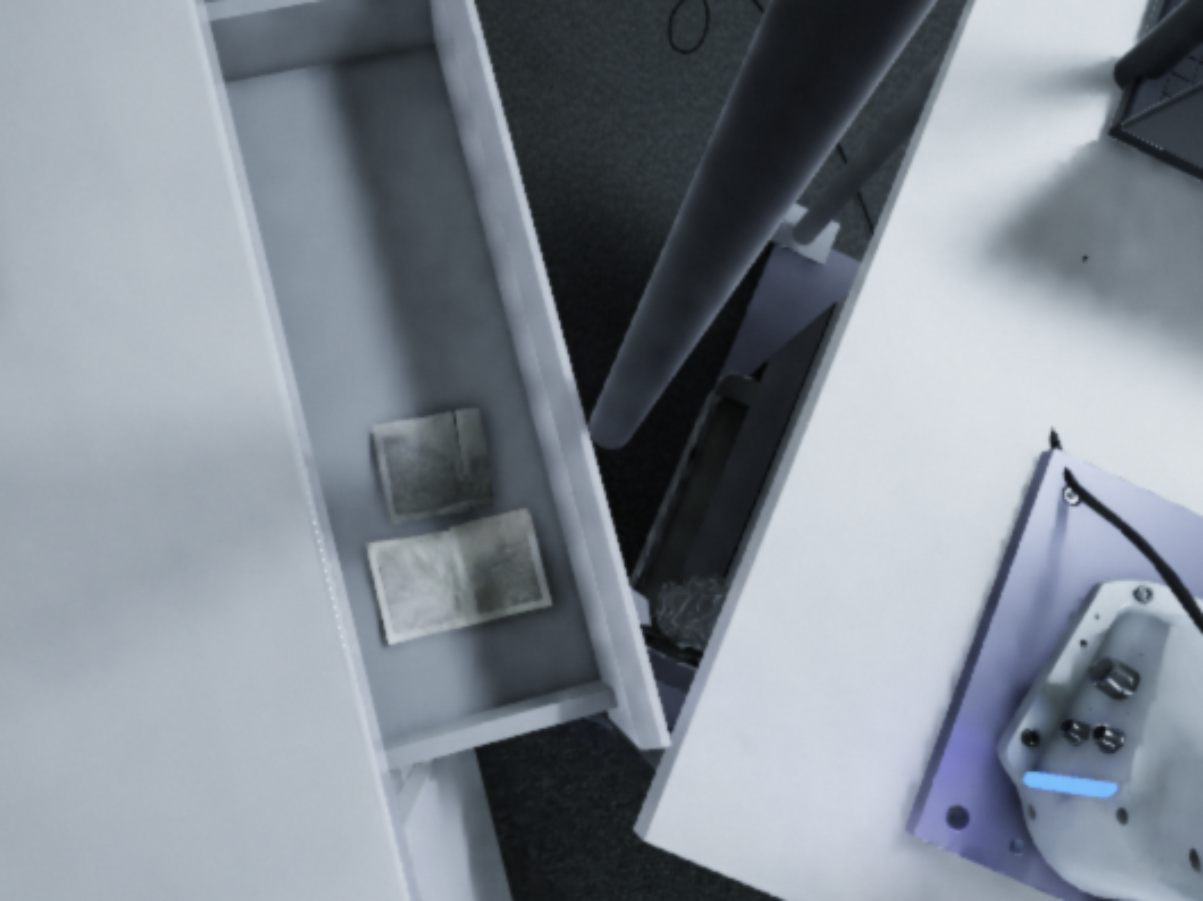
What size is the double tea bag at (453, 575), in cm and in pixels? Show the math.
True size: about 12.4 cm
Opposite edges: (377, 594), (539, 556)
Size in pixels = sqrt((539 - 377)^2 + (594 - 556)^2) = 166 px
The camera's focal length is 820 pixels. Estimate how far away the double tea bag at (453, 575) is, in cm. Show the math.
Distance from the camera = focal length * true size / size in pixels = 820 * 12.4 / 166 = 61.3 cm
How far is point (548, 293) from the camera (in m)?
0.517
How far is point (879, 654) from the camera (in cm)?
59.5
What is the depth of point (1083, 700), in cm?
56.9
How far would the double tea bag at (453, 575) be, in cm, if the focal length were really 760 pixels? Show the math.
Distance from the camera = focal length * true size / size in pixels = 760 * 12.4 / 166 = 56.8 cm
